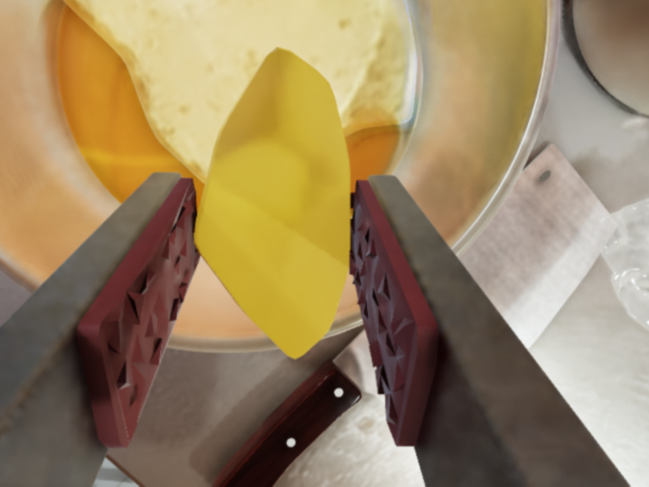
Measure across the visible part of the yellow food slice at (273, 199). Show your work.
Physical span ≈ 2.6 cm
Opposite edges: (204, 182), (350, 218)
Span in the image = √((350 − 204)² + (218 − 182)²) = 150 px
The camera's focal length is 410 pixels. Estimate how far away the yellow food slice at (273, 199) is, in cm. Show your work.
Distance = focal length × physical span / span in the image = 410 × 2.6 / 150 = 7.1 cm
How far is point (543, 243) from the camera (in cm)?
25.2
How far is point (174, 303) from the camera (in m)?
0.06
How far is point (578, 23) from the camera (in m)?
0.24
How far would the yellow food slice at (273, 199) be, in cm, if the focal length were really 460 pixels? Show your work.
Distance = focal length × physical span / span in the image = 460 × 2.6 / 150 = 8.0 cm
